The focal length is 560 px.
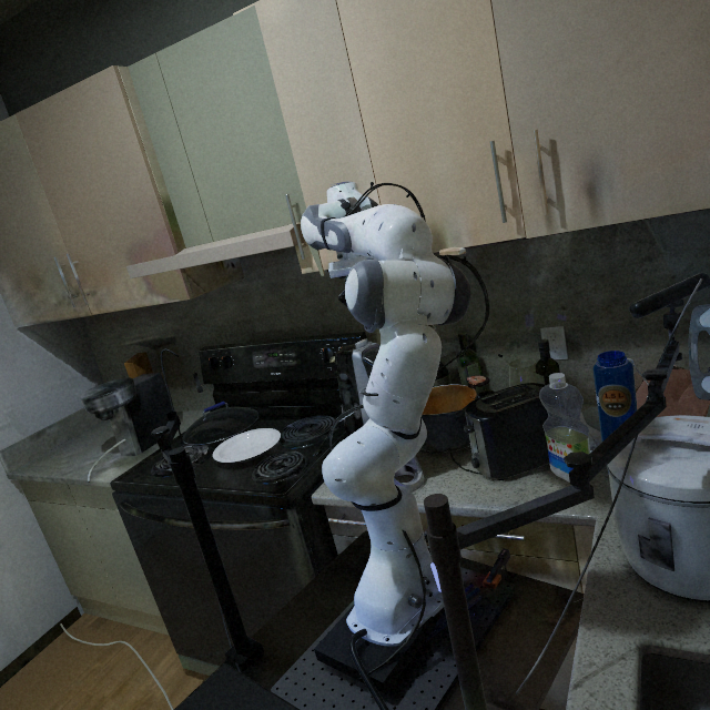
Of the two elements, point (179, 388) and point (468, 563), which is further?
point (179, 388)

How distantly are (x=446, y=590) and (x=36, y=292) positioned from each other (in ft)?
7.434

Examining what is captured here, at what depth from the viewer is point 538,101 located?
1323 mm

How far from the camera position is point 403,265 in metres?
0.927

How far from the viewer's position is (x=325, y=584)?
1.359 m

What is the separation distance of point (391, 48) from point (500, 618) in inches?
53.74

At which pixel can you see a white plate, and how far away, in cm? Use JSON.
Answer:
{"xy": [239, 452], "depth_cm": 193.8}

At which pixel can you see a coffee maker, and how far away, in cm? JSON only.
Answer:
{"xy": [140, 402], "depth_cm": 230.8}

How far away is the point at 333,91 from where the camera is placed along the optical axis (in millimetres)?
1537

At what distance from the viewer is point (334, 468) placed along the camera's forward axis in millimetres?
1003

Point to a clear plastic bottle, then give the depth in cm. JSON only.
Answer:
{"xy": [558, 408], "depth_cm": 134.2}

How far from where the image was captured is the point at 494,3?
1292 millimetres

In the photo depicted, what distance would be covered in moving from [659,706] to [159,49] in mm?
2456

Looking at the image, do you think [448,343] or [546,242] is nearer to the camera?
[546,242]

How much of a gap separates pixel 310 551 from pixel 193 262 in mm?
1022

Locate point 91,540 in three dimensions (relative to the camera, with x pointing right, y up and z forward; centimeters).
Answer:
(-112.9, -79.6, 239.8)

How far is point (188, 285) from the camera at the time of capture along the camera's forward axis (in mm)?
1977

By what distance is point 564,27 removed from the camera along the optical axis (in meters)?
1.248

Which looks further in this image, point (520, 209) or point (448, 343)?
point (448, 343)

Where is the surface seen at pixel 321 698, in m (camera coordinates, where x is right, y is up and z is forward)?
(-0.063, -0.636, 1.038)
